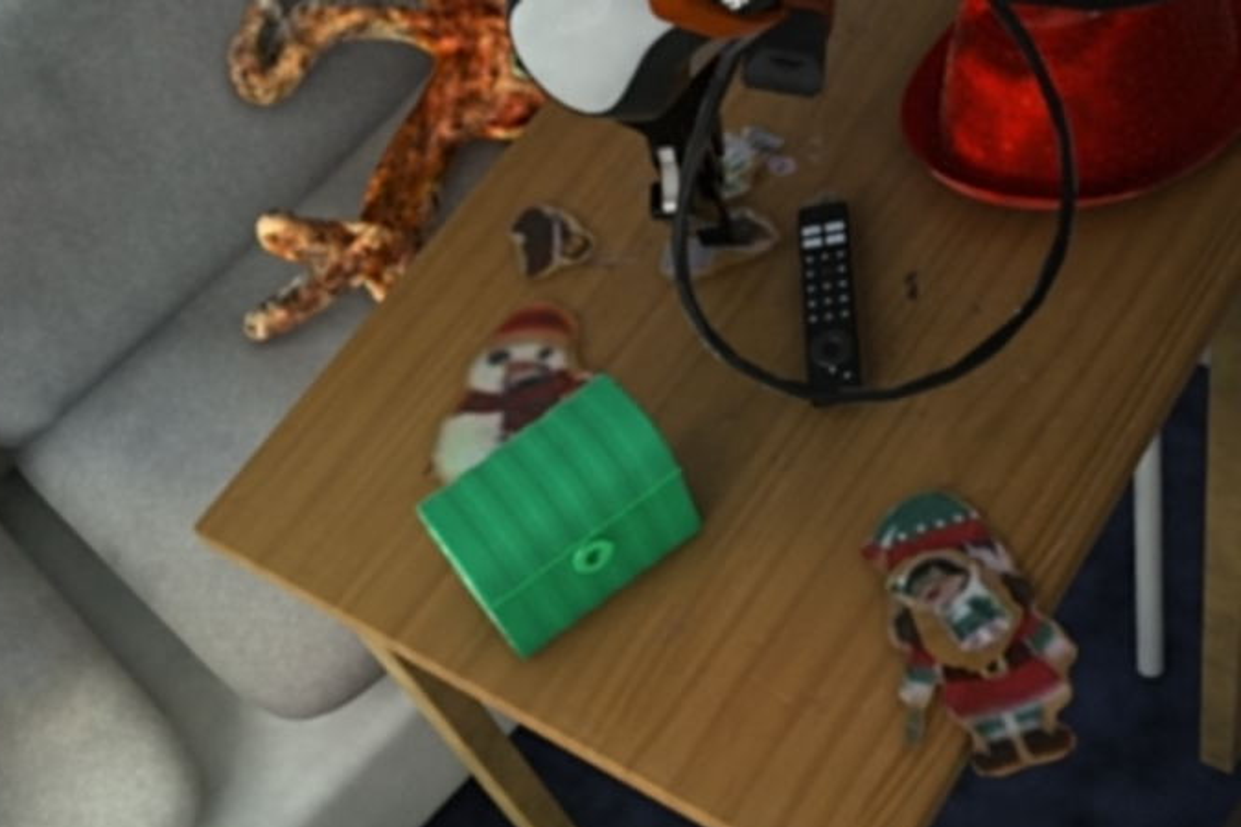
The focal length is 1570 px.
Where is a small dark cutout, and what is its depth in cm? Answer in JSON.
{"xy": [542, 247], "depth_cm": 106.1}
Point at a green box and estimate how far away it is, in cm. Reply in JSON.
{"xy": [564, 533], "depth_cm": 82.5}
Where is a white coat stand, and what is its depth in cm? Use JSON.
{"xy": [1151, 570], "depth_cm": 168.6}
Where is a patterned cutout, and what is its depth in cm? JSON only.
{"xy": [1019, 700], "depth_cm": 77.0}
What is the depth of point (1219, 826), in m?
1.62
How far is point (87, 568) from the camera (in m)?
1.92
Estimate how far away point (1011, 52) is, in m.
0.91
